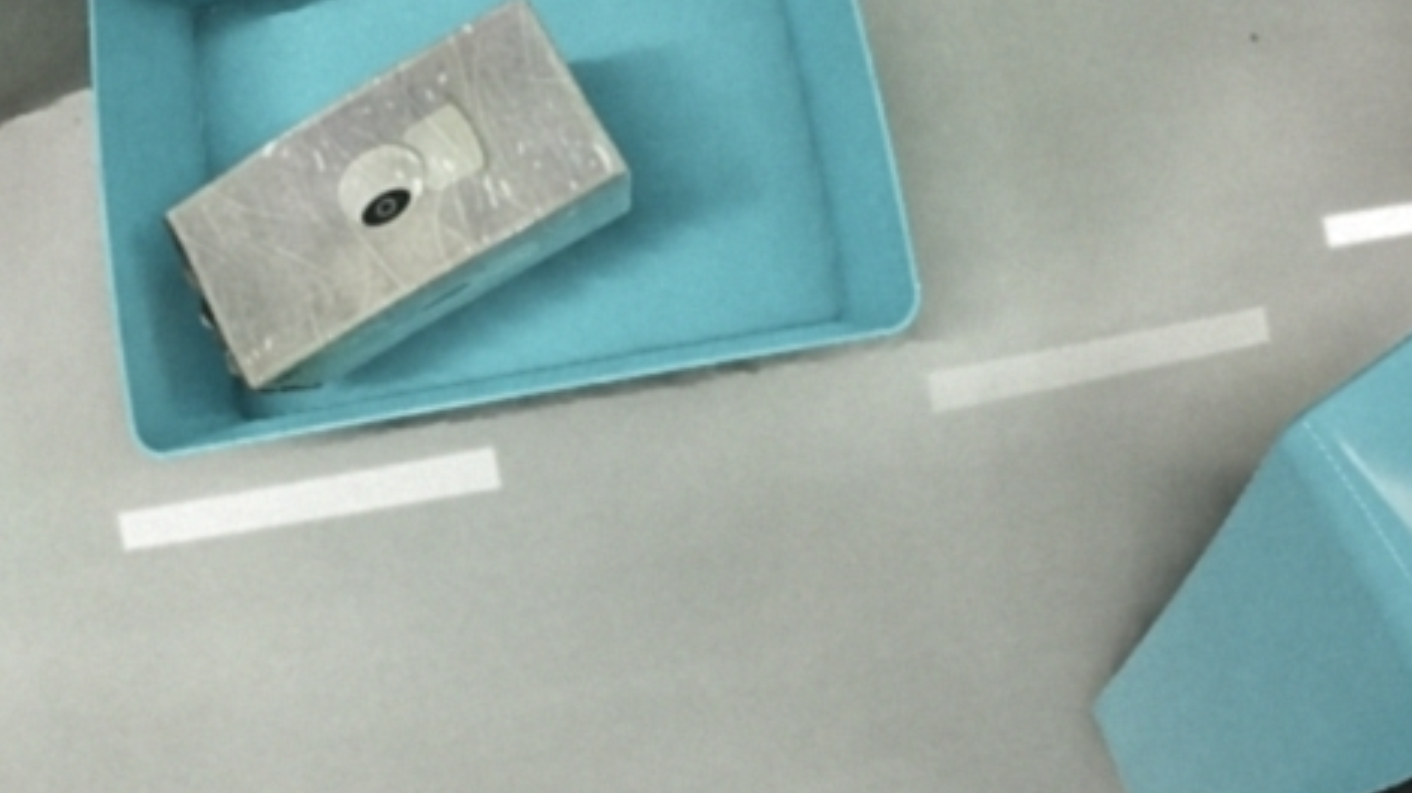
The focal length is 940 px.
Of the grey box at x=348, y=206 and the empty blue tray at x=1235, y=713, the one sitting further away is the grey box.
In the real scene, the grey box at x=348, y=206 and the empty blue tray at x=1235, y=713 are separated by 14.6 inches, point to point.
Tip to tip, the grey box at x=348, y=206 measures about 6.7 inches.
